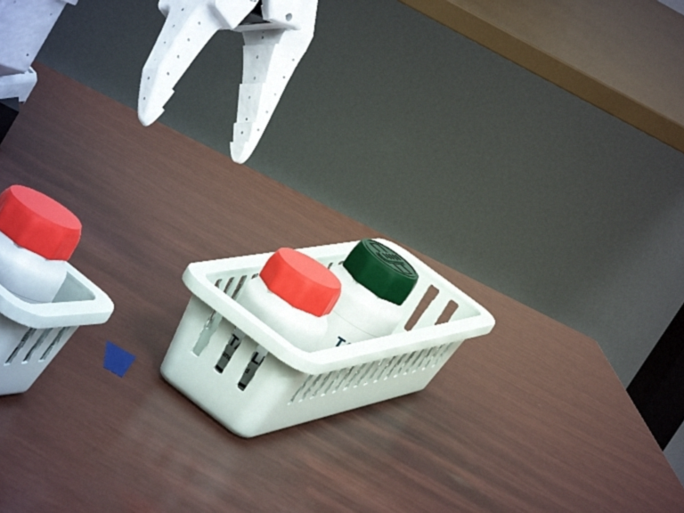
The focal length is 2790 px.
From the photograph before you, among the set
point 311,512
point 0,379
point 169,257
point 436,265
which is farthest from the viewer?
point 436,265

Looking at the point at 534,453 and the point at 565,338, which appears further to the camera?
the point at 565,338

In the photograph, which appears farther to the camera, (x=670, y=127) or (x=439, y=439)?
(x=670, y=127)

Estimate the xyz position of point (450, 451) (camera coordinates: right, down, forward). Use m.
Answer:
(0.057, 0.103, 1.475)

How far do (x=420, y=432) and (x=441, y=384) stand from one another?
3.79 inches

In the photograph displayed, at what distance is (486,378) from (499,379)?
1.3 cm

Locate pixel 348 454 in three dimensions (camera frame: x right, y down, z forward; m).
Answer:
(0.003, 0.099, 1.385)

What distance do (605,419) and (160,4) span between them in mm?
484

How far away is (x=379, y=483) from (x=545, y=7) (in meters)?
1.958

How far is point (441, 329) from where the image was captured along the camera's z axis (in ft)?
4.768

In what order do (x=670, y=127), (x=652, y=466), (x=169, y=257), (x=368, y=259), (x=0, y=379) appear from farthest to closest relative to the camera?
(x=670, y=127)
(x=652, y=466)
(x=169, y=257)
(x=368, y=259)
(x=0, y=379)

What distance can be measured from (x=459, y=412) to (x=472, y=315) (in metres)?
0.056

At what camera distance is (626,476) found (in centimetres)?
160.9

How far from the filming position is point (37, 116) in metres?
1.594

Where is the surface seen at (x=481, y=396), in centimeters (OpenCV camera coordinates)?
(8.0, 8.0, 158.9)

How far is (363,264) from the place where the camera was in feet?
4.596

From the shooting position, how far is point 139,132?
167.8cm

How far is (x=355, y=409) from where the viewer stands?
1451 millimetres

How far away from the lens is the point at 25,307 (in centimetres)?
115.6

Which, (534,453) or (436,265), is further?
(436,265)

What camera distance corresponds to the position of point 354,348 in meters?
1.345

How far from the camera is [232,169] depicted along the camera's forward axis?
171.8cm

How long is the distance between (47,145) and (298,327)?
295 mm
